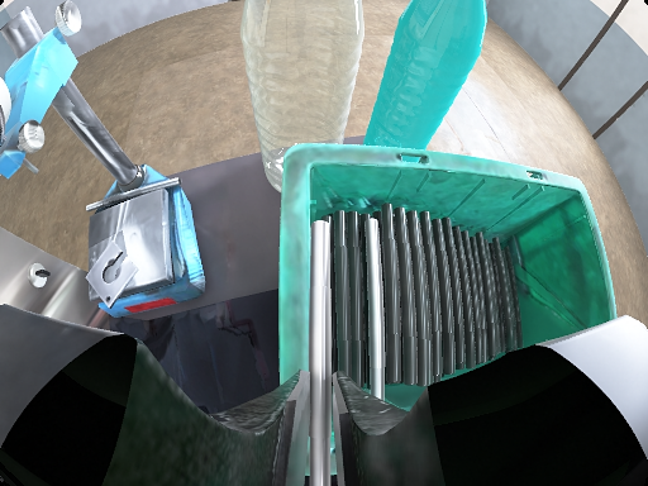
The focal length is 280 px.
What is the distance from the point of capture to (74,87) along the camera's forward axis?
14.4 cm

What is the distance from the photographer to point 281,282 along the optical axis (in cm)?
15.0

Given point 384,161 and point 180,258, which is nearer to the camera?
point 384,161

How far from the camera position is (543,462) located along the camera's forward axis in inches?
0.76

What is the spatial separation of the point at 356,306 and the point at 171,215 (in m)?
0.23

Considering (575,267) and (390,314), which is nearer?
(390,314)

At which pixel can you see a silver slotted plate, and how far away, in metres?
(124, 272), 0.226 metres

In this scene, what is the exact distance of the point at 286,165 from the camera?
0.17 metres

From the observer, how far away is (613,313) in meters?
0.15

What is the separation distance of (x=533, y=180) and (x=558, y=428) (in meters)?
0.25

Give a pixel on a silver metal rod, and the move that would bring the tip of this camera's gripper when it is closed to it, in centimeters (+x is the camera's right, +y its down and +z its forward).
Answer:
[315,355], offset (-0.2, -0.5, 0.3)

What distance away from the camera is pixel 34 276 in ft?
0.50

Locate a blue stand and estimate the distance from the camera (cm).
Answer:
(61, 98), 13.6 cm

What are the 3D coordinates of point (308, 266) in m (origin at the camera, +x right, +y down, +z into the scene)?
(-0.009, 0.013, 0.154)

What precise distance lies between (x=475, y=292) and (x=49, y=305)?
423 mm

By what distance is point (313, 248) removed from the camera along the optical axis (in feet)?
0.45

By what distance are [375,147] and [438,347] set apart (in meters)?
0.15

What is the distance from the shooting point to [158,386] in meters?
0.01

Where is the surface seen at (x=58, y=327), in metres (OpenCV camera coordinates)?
(-0.017, 0.006, 0.012)

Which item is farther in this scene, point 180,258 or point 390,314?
point 180,258
